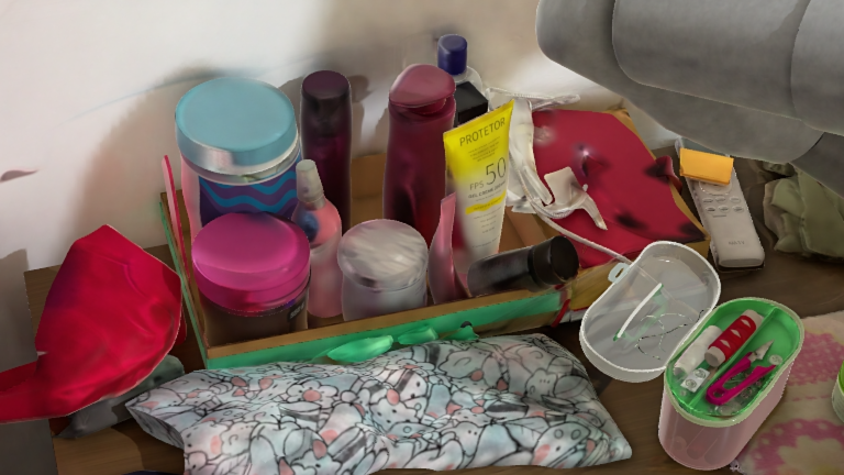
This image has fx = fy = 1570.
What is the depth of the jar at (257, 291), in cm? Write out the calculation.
True span ≈ 10.3 cm
Edges: (243, 214), (266, 336)
Apparent span = √((266 - 243)² + (336 - 214)²) = 124 px
Depth = focal length × true span / apparent span = 1570 × 10.3 / 124 = 130.4 cm
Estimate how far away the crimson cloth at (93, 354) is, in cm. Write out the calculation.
True span ≈ 15.5 cm
Edges: (59, 416), (149, 254)
Apparent span = √((149 - 59)² + (416 - 254)²) = 185 px
Depth = focal length × true span / apparent span = 1570 × 15.5 / 185 = 131.5 cm
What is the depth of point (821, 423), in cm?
128.2
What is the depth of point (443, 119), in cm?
128.9
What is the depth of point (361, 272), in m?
1.281
